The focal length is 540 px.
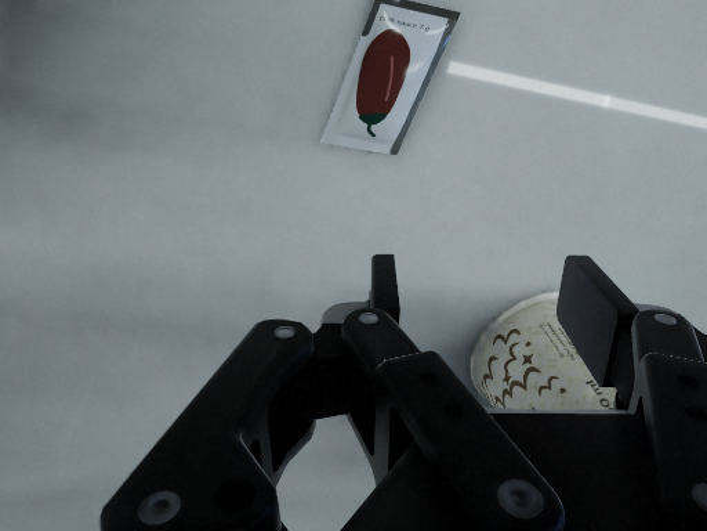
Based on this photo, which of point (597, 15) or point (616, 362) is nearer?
point (616, 362)

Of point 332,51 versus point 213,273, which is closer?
point 332,51

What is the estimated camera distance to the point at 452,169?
261 mm

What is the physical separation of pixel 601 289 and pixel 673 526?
7.7cm

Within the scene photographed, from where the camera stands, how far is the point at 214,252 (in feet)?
0.86

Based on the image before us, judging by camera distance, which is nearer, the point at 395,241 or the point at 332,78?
the point at 332,78

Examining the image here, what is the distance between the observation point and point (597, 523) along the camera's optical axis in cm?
7.5

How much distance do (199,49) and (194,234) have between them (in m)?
0.08

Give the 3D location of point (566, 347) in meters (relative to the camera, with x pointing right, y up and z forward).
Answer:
(0.107, -0.041, 0.273)

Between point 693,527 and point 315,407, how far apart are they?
73mm

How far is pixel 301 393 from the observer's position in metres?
0.12

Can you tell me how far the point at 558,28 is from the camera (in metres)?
0.24

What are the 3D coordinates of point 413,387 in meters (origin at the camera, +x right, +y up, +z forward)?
(0.010, -0.021, 0.093)

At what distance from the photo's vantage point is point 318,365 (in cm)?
11.7

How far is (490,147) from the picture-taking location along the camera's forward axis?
0.26 m

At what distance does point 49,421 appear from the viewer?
29.7 cm

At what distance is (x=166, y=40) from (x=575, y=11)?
0.17m

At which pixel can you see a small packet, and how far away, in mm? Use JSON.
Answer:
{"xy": [414, 38], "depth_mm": 223}
